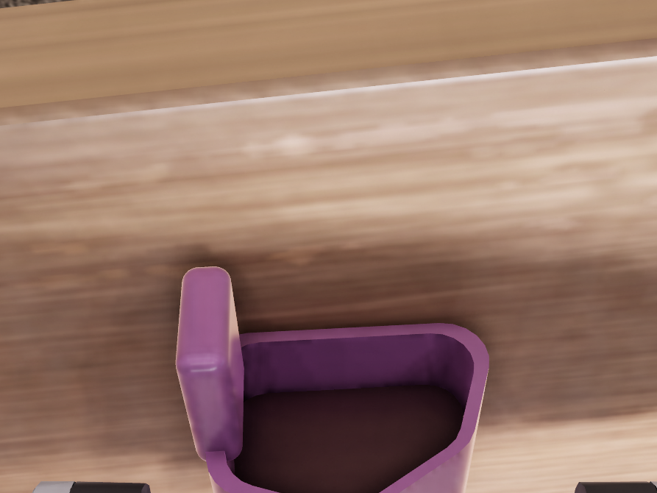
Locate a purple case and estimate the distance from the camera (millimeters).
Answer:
(249, 398), 133 millimeters

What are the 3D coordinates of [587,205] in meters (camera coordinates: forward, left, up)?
(0.112, -0.032, 0.005)

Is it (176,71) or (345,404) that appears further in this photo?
(345,404)

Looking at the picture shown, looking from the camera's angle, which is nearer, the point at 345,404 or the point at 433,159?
the point at 433,159

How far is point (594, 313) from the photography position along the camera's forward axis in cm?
12.8

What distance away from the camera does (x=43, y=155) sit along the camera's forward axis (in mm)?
102

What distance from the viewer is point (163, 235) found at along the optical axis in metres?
0.112

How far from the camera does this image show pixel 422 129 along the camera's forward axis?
0.335 ft

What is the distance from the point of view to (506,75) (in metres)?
0.097

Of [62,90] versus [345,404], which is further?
[345,404]

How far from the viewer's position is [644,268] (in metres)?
0.121

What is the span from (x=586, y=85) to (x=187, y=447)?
0.288 feet

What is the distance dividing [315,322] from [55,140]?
0.145 ft

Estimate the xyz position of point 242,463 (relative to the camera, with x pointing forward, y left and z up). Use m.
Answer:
(0.125, 0.012, -0.030)

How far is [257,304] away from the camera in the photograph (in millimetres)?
123

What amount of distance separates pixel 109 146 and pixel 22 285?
1.09 inches

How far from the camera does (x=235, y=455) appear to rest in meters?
0.115
